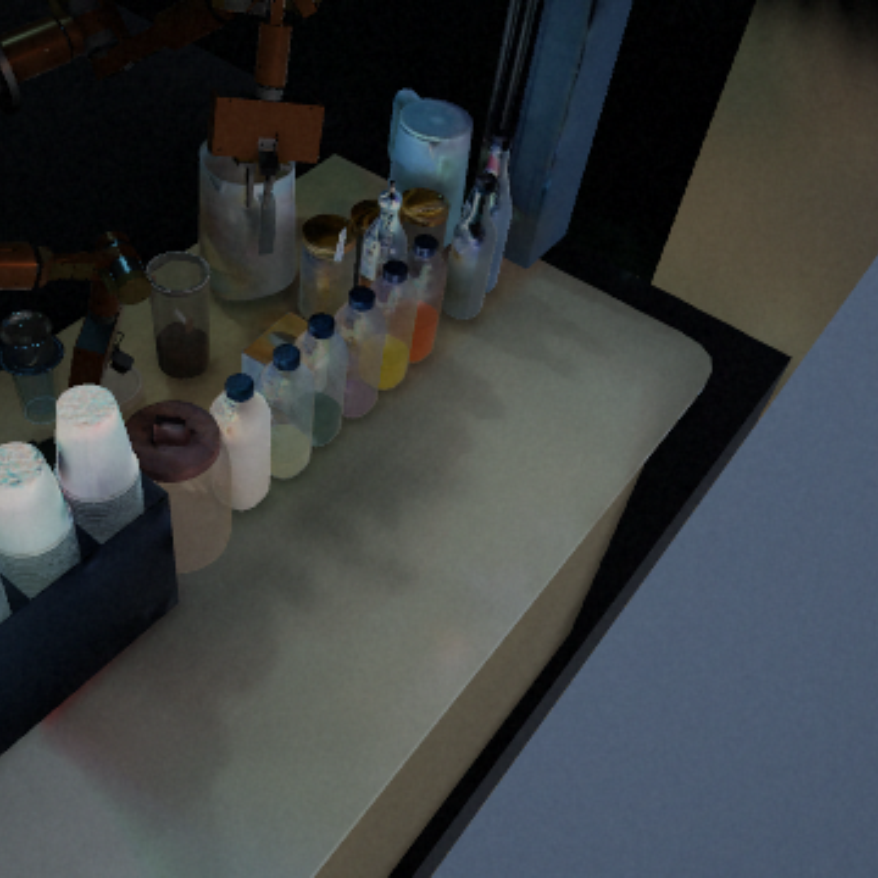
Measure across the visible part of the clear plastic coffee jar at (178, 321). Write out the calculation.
Real span ~ 20.3 cm
Endpoints: (178, 251), (178, 378)
Span in the image = 378 - 251 = 127 px
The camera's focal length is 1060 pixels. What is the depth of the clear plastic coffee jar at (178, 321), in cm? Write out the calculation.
Depth = focal length * real span / span in the image = 1060 * 20.3 / 127 = 169.4 cm
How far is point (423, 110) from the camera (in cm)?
187.3
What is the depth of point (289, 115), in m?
1.501
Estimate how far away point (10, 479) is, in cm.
107.5
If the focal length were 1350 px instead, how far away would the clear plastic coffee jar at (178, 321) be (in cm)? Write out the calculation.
Depth = focal length * real span / span in the image = 1350 * 20.3 / 127 = 215.8 cm
